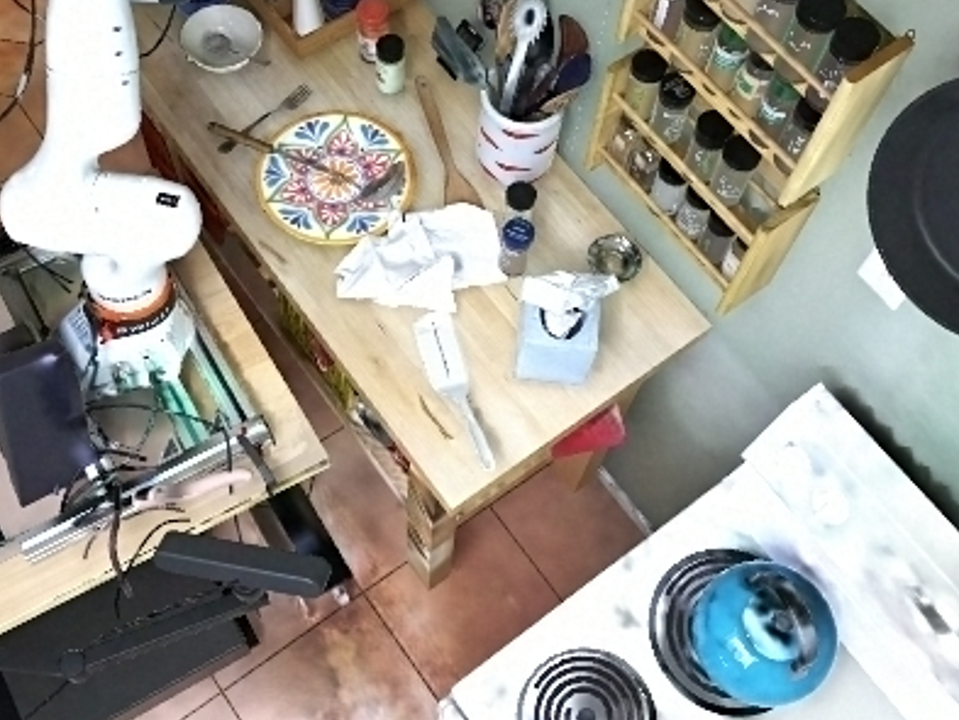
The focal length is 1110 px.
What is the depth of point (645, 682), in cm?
156.6
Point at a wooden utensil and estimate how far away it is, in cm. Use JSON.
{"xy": [459, 194], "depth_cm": 188.5}
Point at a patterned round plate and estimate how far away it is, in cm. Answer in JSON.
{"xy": [289, 184], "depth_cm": 187.1}
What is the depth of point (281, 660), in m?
2.446
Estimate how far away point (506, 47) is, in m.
1.756
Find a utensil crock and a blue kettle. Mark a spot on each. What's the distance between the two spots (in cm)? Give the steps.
Utensil crock: pixel (506, 140), depth ≈ 178.8 cm
Blue kettle: pixel (723, 623), depth ≈ 150.6 cm
Offset across the image ≈ 76.6 cm
Depth offset = 178.8 - 150.6 = 28.2 cm
Total distance = √(offset across the image² + depth offset²) = √(76.6² + 28.2²) = 81.6 cm
